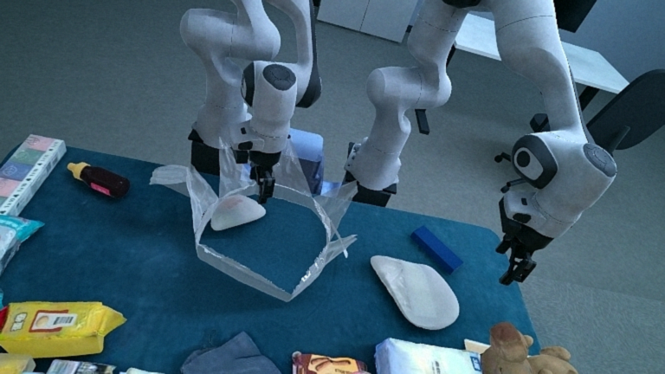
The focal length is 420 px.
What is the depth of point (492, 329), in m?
0.908
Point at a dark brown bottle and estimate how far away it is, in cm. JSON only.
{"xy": [102, 177], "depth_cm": 101.6}
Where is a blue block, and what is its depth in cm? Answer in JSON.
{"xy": [437, 251], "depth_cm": 117.3}
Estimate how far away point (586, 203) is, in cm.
75.1
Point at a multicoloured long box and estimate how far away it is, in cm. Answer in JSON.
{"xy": [35, 166], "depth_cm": 100.0}
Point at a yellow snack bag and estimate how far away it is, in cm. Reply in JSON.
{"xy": [71, 319], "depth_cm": 73.1}
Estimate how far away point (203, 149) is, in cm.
128.4
